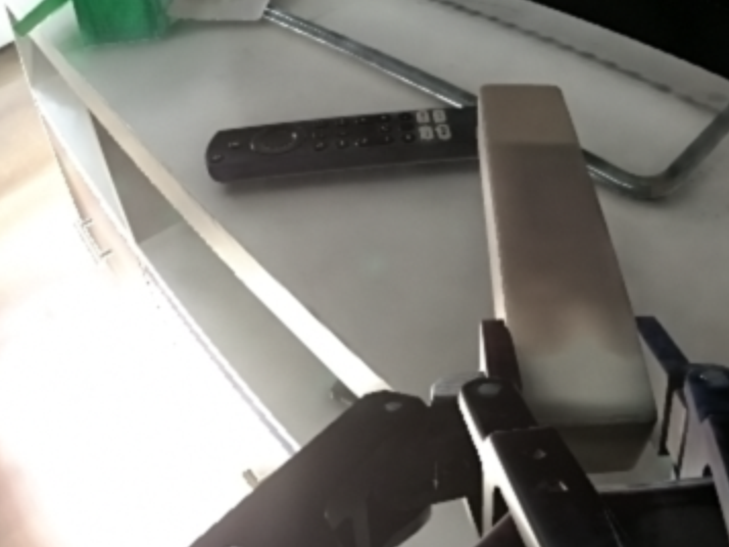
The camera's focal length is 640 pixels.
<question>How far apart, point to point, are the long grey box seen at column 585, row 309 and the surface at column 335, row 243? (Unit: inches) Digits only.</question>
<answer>5.9</answer>
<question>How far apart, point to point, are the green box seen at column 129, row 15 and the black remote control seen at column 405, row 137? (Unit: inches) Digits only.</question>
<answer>12.5</answer>
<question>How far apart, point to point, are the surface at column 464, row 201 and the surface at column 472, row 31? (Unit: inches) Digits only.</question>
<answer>8.5</answer>
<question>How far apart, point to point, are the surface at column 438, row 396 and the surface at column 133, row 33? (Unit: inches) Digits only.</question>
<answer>19.0</answer>
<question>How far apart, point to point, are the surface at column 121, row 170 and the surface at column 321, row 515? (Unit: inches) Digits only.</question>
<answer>21.4</answer>
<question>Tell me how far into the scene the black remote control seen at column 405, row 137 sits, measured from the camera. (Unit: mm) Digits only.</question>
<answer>313</answer>
